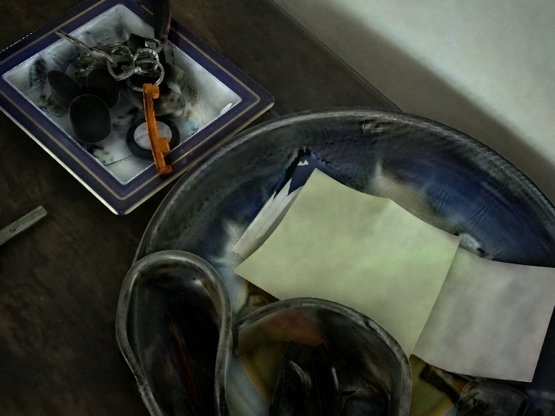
range to the surface at [515, 233] (meters):
0.572
the surface at [43, 33] vs the surface at [76, 393] nearer camera:
surface at [76, 393]
the surface at [251, 226] distance from lens (meters):
0.578
depth of the surface at [53, 266] (meters):
0.571
camera-to-surface at [175, 141] distance (meters):
0.614
depth to the surface at [100, 262] (meters):
0.574
